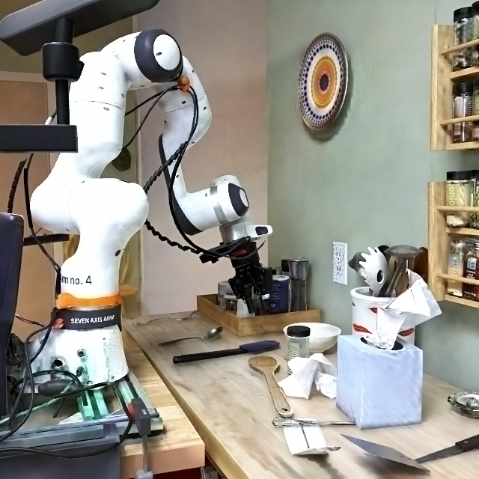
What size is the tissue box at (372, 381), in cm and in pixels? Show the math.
Physical size ≈ 15.5 cm
Opposite edges: (336, 381), (422, 381)
Apparent size = 422 − 336 = 86 px
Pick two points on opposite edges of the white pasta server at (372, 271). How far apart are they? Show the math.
Physical size ≈ 4.9 cm
Opposite edges: (364, 273), (387, 268)
Apparent size = √((387 − 364)² + (273 − 268)²) = 24 px
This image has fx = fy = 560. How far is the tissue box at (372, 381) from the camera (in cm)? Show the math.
Distance from the camera = focal length × physical size ÷ apparent size = 560 × 15.5 ÷ 86 = 100.9 cm
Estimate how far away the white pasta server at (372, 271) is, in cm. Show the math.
Distance from the camera = focal length × physical size ÷ apparent size = 560 × 4.9 ÷ 24 = 114.3 cm
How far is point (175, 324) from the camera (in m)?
1.704
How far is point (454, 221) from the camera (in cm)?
104.5
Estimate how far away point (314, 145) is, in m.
1.651
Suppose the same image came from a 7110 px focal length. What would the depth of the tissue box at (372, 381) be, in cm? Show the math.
Distance from the camera = focal length × physical size ÷ apparent size = 7110 × 15.5 ÷ 86 = 1281.5 cm
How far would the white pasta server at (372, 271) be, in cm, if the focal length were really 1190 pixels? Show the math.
Distance from the camera = focal length × physical size ÷ apparent size = 1190 × 4.9 ÷ 24 = 243.0 cm
